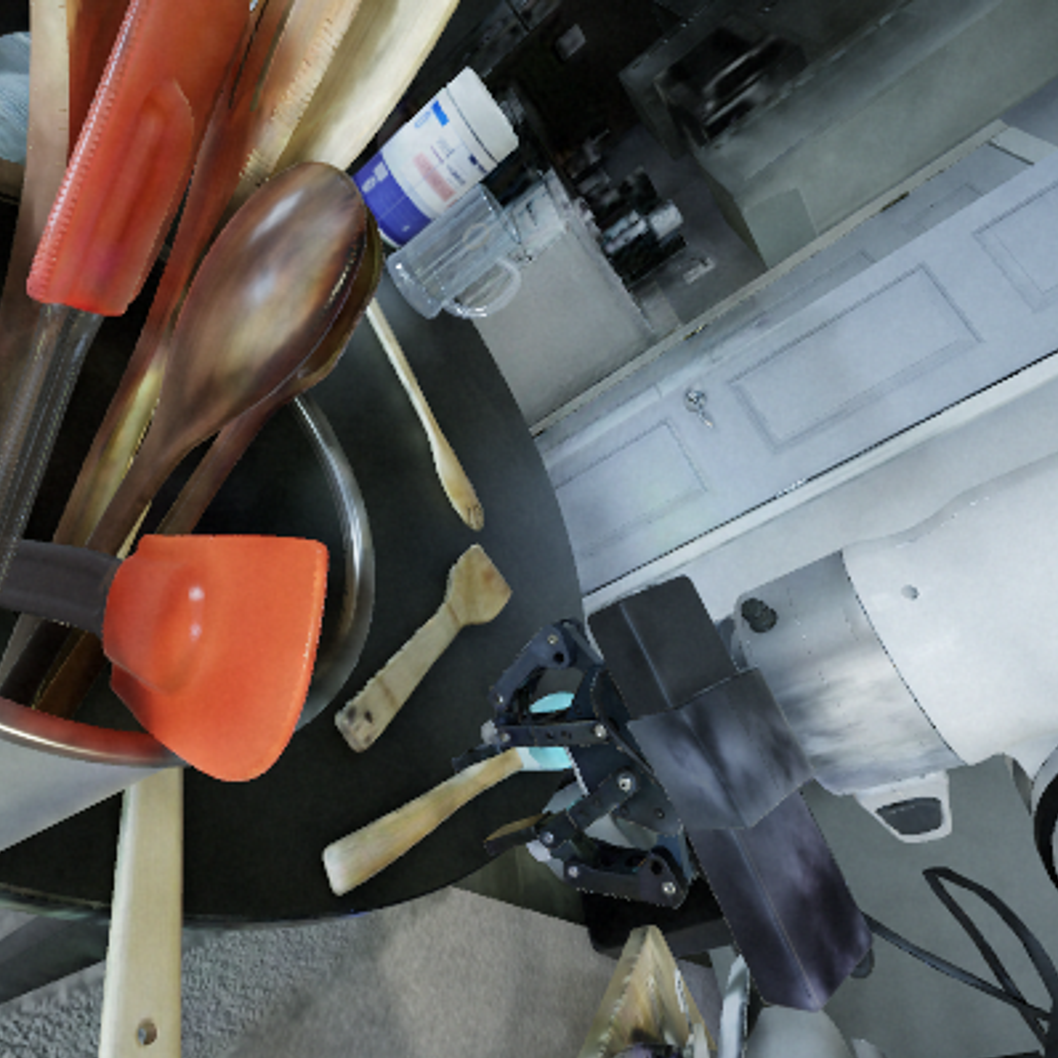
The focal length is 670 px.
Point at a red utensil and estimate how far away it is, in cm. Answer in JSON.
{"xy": [206, 665], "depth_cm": 10.3}
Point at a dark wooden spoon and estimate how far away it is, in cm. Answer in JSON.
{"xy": [296, 301], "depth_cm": 14.8}
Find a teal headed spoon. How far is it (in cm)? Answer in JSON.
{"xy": [346, 857], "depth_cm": 32.9}
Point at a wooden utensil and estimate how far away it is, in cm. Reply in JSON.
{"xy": [463, 588], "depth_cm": 57.1}
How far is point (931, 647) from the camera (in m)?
0.222
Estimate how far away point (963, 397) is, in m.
1.790
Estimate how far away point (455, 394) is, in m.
0.834
